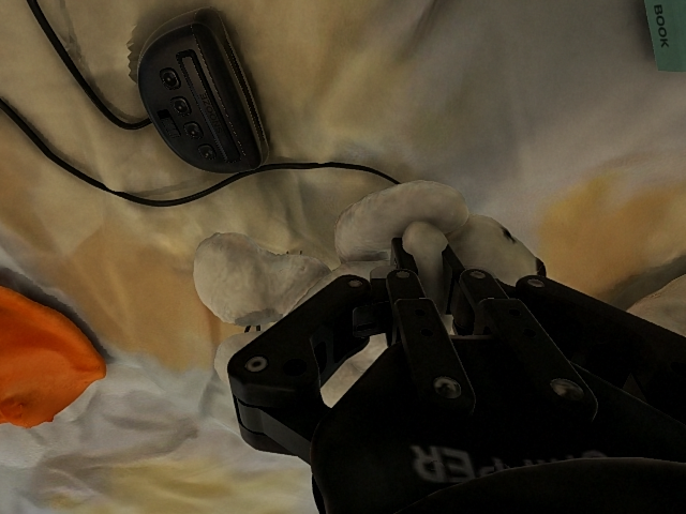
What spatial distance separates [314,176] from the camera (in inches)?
10.75

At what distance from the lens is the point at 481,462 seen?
63mm

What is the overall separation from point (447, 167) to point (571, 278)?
0.670 feet

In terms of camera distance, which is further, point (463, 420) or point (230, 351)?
point (230, 351)

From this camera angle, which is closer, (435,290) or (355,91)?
(435,290)

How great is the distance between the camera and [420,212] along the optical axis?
154 millimetres

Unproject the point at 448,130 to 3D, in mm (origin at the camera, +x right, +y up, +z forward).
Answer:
(82, 99, 257)

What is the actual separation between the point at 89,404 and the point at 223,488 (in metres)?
0.31

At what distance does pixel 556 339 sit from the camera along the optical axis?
120 millimetres

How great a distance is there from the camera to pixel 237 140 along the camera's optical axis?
0.743 ft

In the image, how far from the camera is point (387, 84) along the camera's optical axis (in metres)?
0.22

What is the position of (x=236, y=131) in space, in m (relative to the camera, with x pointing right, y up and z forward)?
(-0.072, 0.085, 0.222)

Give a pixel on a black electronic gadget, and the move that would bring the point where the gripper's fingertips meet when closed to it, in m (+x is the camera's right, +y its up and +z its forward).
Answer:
(189, 130), offset (-0.140, 0.084, 0.051)

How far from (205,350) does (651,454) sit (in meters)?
0.39

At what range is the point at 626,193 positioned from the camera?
311 mm

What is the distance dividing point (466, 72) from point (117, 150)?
0.852 feet

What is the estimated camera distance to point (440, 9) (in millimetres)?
203
